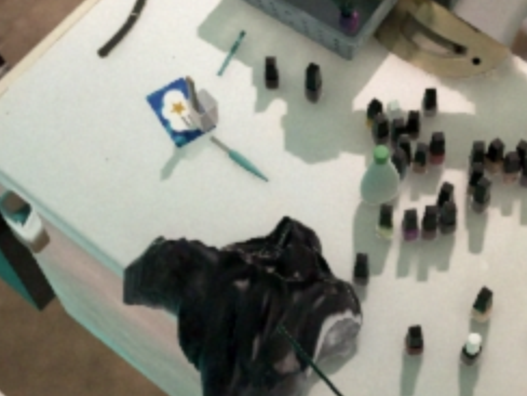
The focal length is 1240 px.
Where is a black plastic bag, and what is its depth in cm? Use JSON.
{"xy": [258, 368], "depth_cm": 167.2}
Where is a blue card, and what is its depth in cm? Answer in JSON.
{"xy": [182, 126], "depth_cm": 193.6}
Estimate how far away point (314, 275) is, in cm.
172.9
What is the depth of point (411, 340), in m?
1.711
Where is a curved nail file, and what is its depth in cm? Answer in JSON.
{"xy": [128, 24], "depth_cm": 202.8}
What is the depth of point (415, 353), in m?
1.745
